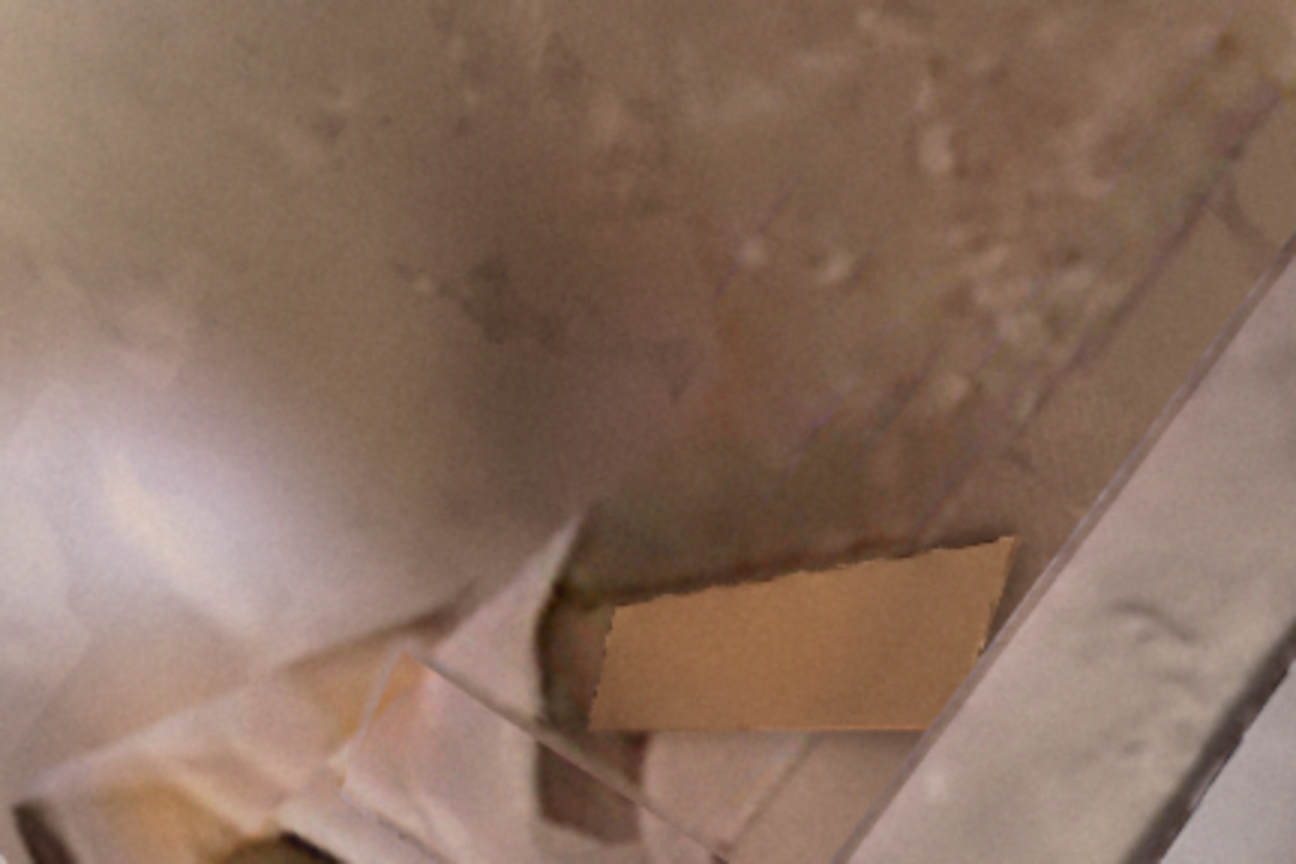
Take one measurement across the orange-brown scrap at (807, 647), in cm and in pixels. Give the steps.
Physical span ≈ 4.6 cm
Edge pixels: (795, 573), (821, 728)
Apparent span = sqrt((821 - 795)^2 + (728 - 573)^2) = 157 px
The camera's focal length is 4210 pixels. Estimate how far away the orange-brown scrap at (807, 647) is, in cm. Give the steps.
Depth = focal length * physical span / apparent span = 4210 * 4.6 / 157 = 123.4 cm
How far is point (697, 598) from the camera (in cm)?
123.4
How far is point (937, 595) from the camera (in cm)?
120.4
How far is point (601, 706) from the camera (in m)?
1.248
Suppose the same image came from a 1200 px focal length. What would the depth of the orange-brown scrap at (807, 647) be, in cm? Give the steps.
Depth = focal length * physical span / apparent span = 1200 * 4.6 / 157 = 35.2 cm
